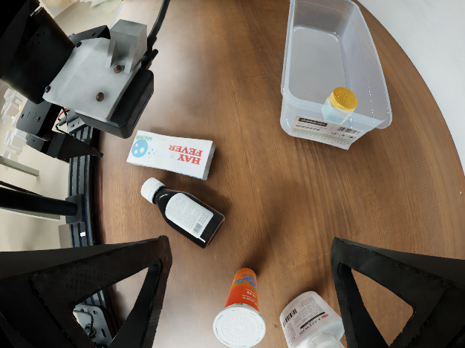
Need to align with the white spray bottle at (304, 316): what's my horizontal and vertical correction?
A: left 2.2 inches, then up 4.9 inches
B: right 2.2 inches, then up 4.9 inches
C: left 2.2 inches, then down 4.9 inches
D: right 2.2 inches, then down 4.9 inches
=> D
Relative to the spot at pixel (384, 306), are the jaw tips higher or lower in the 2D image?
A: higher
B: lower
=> A
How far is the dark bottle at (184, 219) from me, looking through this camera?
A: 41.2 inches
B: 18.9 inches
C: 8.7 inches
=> C
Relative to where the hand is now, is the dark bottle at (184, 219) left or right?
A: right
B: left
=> B
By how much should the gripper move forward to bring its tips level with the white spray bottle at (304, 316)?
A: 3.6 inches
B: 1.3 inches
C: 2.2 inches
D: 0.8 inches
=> C
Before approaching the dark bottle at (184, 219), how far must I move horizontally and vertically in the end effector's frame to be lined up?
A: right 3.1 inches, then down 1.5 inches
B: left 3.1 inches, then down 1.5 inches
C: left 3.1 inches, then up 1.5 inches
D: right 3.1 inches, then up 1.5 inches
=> B
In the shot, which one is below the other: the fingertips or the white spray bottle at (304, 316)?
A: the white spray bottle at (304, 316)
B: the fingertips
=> A
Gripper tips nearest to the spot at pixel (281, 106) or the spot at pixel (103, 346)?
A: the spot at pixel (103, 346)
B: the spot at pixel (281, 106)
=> B
